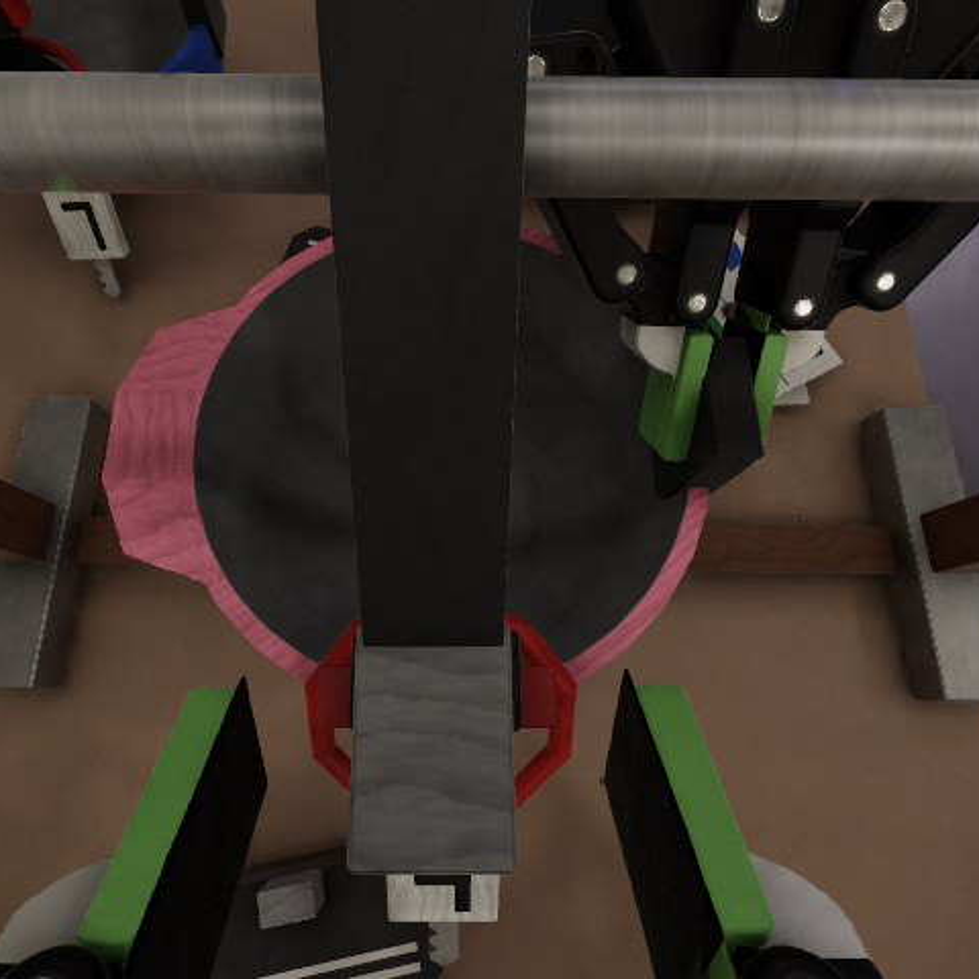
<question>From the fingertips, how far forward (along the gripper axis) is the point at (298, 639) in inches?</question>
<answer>2.2 inches</answer>
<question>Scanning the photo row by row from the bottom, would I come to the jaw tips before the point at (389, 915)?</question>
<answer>no</answer>
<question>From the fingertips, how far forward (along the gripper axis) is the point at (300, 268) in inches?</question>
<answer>5.2 inches</answer>
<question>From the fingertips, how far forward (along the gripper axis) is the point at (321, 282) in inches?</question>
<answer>5.5 inches</answer>
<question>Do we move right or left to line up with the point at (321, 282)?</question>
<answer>left</answer>
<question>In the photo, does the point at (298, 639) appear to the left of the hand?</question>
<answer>yes</answer>
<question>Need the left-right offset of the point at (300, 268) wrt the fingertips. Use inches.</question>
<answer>left 1.8 inches</answer>
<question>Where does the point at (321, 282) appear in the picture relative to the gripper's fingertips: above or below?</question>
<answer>above</answer>
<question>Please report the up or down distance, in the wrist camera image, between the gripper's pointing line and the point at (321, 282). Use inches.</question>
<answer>up 1.9 inches</answer>
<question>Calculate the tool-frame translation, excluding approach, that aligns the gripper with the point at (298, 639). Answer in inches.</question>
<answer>left 1.6 inches / down 1.3 inches</answer>
